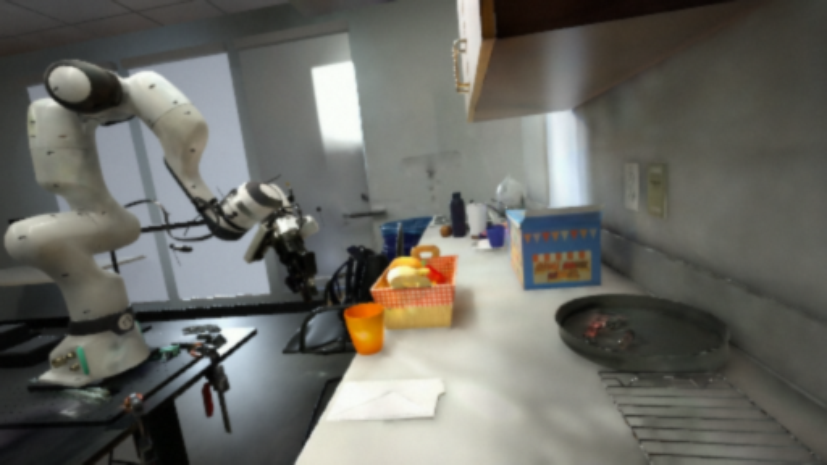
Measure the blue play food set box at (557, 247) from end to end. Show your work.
Actual size: about 20.3 cm
Opposite edges: (555, 208), (560, 287)
Apparent size = sqrt((560 - 555)^2 + (287 - 208)^2) = 79 px
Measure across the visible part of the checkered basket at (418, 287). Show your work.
Actual size: about 18.3 cm
Opposite edges: (371, 287), (455, 287)
Apparent size = 455 - 371 = 84 px
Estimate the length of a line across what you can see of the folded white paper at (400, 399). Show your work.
Actual size: about 15.7 cm
Opposite edges: (336, 401), (439, 398)
Apparent size = sqrt((439 - 336)^2 + (401 - 398)^2) = 103 px
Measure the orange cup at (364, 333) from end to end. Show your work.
Actual size: about 10.1 cm
Opposite edges: (364, 303), (364, 354)
Apparent size = 354 - 303 = 51 px
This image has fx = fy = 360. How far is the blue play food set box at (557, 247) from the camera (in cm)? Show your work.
Depth = focal length * actual size / apparent size = 360 * 20.3 / 79 = 92.5 cm
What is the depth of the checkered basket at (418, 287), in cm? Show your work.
Depth = focal length * actual size / apparent size = 360 * 18.3 / 84 = 78.4 cm
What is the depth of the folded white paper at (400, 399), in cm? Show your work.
Depth = focal length * actual size / apparent size = 360 * 15.7 / 103 = 54.9 cm
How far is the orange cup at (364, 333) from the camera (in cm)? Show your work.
Depth = focal length * actual size / apparent size = 360 * 10.1 / 51 = 71.3 cm
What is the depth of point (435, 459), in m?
0.416
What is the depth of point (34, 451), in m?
0.675
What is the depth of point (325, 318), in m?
1.956
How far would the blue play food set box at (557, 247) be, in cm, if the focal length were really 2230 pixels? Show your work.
Depth = focal length * actual size / apparent size = 2230 * 20.3 / 79 = 573.0 cm
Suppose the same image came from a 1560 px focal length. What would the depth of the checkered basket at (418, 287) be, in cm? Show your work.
Depth = focal length * actual size / apparent size = 1560 * 18.3 / 84 = 339.9 cm
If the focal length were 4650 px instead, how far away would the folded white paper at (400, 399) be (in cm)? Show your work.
Depth = focal length * actual size / apparent size = 4650 * 15.7 / 103 = 708.8 cm
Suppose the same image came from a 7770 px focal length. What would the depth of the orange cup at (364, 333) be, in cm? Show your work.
Depth = focal length * actual size / apparent size = 7770 * 10.1 / 51 = 1538.8 cm
